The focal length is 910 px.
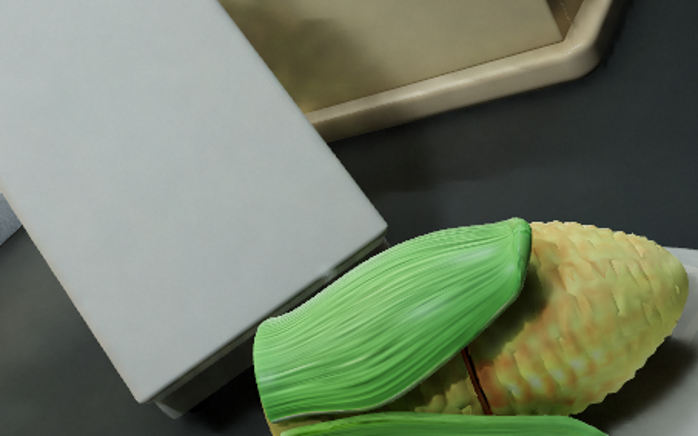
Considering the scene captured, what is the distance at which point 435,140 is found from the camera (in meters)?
0.303

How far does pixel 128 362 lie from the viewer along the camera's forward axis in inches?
8.45

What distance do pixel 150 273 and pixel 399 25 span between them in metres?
0.135

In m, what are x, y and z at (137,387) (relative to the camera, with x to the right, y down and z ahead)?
(-0.050, 0.040, 0.214)

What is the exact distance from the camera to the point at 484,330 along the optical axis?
0.154 meters

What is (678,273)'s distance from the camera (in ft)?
0.527

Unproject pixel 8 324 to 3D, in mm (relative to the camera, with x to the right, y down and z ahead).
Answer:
(-139, 43, 365)

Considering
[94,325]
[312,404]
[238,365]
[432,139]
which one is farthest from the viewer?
[432,139]

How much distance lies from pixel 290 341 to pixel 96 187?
0.082 m

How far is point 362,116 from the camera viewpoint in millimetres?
330

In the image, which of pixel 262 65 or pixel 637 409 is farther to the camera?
pixel 262 65

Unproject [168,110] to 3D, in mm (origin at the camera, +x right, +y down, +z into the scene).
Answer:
(-45, -27, 225)

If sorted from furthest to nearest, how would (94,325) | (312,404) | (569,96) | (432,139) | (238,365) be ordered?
(432,139), (569,96), (238,365), (94,325), (312,404)

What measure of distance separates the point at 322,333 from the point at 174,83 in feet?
0.305

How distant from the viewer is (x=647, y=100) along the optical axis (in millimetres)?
257

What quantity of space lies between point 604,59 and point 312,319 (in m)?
0.167

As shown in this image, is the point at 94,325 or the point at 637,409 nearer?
the point at 637,409

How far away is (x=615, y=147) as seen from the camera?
24.6 centimetres

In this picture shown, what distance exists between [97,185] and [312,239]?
0.178 ft

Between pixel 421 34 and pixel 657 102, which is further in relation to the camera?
pixel 421 34

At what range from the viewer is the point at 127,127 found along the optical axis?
8.80 inches

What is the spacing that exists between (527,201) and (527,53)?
68 mm

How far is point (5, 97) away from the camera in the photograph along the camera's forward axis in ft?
0.735
